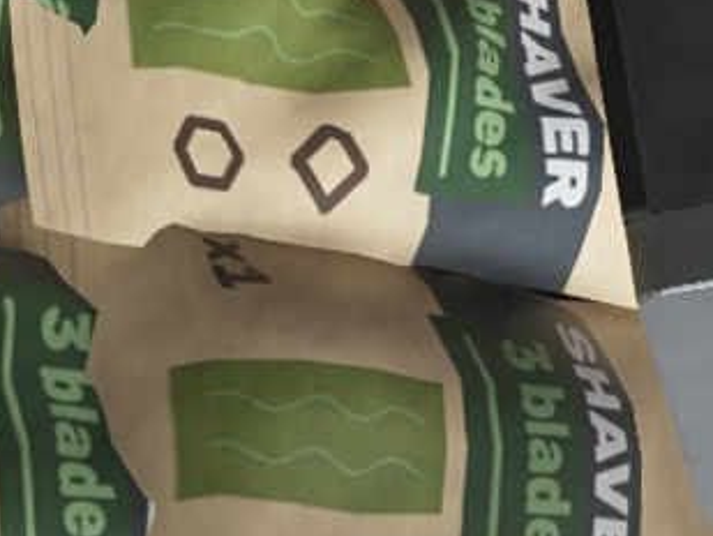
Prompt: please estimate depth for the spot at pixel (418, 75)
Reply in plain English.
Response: From where the picture was taken, the spot at pixel (418, 75) is about 318 millimeters away.

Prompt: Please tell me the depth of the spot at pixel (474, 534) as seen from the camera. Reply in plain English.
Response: The spot at pixel (474, 534) has a depth from the camera of 304 millimeters.

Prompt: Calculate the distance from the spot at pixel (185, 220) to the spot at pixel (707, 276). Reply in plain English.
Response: Straight-line distance, the spot at pixel (185, 220) to the spot at pixel (707, 276): 137 millimeters.

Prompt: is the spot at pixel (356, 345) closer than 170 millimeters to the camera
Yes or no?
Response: No.

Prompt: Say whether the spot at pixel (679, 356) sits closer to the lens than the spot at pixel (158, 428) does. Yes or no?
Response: Yes.

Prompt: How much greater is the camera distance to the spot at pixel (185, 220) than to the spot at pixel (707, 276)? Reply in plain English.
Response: The additional distance from the camera to the spot at pixel (185, 220), beyond the spot at pixel (707, 276), is 129 millimeters.

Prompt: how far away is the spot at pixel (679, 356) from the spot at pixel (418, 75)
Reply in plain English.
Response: The Euclidean distance from the spot at pixel (418, 75) to the spot at pixel (679, 356) measures 139 millimeters.

